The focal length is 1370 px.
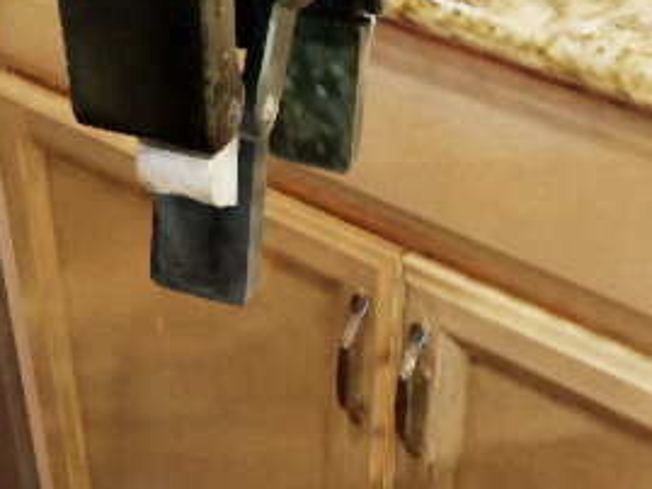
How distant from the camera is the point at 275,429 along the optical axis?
1133mm

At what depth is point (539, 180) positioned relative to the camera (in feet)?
2.702

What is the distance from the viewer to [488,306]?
0.901m

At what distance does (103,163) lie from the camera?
1.087 metres

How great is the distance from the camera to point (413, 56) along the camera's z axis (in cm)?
84.2

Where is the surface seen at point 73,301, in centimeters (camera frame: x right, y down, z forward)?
(-22.8, 5.2, 123.6)

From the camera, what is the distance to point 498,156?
2.739 feet

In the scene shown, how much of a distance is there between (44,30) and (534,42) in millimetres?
453

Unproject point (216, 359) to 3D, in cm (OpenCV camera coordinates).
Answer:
(-9.1, 9.6, 113.7)

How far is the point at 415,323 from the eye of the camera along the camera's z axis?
94.1 centimetres

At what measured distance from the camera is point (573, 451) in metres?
0.925

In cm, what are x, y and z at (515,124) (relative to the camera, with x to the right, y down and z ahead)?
(11.2, -7.0, 81.6)

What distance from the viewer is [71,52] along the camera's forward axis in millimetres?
228
